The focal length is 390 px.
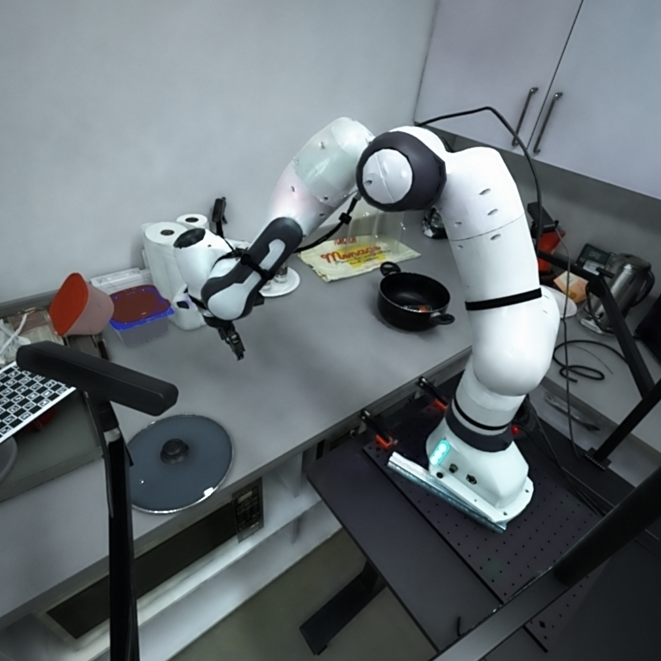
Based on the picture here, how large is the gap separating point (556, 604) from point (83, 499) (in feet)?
3.00

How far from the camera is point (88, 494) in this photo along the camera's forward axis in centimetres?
81.5

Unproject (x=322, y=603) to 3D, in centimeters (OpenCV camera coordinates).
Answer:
(-2.9, 102.8, 148.7)

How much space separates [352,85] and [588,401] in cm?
130.0

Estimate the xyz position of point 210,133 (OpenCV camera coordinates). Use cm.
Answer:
(-36.6, -60.0, 120.1)

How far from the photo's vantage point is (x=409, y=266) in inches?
66.31

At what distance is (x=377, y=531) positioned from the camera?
0.76 metres

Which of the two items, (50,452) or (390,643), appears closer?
(50,452)

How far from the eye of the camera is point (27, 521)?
76.4cm

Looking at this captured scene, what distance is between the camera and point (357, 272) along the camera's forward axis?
1.59 meters

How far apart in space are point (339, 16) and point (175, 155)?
2.239 feet

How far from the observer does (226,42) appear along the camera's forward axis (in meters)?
1.09

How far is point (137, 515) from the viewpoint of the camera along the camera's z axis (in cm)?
79.1

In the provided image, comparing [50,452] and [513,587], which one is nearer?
[513,587]

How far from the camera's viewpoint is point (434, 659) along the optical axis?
0.35m

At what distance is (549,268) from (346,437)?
1128 millimetres

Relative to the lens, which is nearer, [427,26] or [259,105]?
[259,105]
